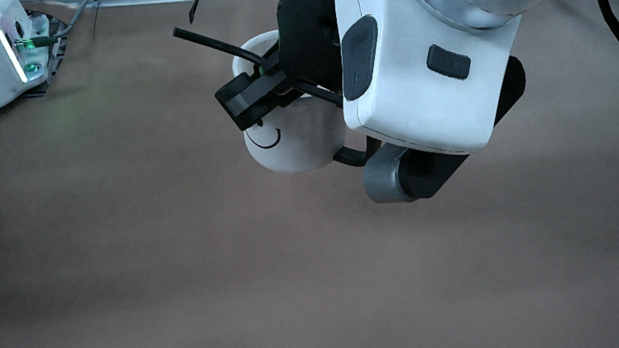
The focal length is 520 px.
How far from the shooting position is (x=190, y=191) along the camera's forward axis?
59.7 cm

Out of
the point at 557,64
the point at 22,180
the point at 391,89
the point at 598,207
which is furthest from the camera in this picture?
the point at 557,64

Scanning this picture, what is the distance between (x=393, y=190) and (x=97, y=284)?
39.4 cm

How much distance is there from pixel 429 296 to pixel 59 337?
0.356 meters

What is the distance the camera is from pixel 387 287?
51.6cm

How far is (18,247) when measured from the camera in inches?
21.89

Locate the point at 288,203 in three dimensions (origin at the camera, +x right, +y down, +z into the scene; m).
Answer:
(-0.023, 0.033, 0.583)

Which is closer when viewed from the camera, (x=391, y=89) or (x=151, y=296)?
(x=391, y=89)

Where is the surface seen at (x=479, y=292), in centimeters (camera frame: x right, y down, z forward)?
(16.7, 11.6, 51.1)

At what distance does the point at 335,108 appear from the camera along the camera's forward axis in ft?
1.296

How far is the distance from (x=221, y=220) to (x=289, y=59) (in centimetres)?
32.5

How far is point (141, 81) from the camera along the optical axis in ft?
2.349

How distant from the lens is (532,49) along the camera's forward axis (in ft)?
2.417

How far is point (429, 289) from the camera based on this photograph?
0.514 meters

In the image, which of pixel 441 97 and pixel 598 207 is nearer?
pixel 441 97

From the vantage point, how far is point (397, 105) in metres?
0.197

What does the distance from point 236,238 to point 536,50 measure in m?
0.499

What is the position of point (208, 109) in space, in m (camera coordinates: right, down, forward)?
(-0.132, -0.083, 0.678)

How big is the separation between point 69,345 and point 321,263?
251 millimetres

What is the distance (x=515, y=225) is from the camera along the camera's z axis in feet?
1.826

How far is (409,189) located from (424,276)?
307 millimetres

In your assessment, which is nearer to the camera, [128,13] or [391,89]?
[391,89]

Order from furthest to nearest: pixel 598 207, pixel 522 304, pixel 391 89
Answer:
1. pixel 598 207
2. pixel 522 304
3. pixel 391 89
